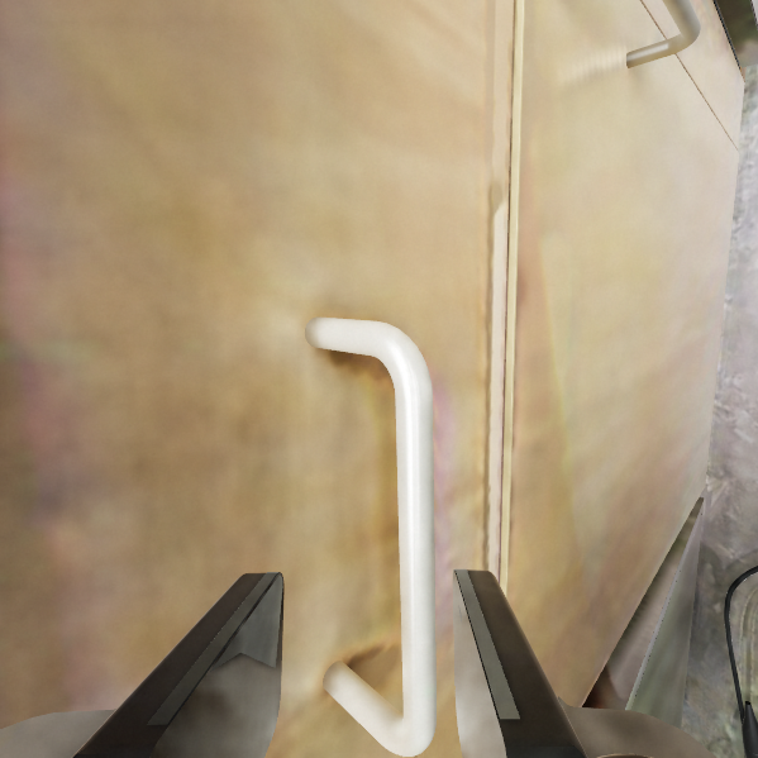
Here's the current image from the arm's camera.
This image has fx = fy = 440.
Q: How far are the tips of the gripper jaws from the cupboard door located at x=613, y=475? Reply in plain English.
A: 28.5 centimeters in a straight line.
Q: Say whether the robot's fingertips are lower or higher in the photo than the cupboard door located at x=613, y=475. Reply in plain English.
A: In the photo, the robot's fingertips appear lower than the cupboard door located at x=613, y=475.
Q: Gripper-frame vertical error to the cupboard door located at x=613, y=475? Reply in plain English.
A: It's 1.6 centimeters down in the gripper's frame.
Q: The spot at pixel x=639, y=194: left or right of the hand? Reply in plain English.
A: I'd say right.
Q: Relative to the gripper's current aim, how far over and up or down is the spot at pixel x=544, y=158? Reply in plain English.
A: Correction is 6.5 centimeters right and 13.9 centimeters up.
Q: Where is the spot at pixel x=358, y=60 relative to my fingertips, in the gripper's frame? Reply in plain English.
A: Move 0.7 centimeters left, 12.4 centimeters up and 3.6 centimeters forward.
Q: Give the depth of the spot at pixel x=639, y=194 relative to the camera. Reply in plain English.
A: 28.8 centimeters, roughly.
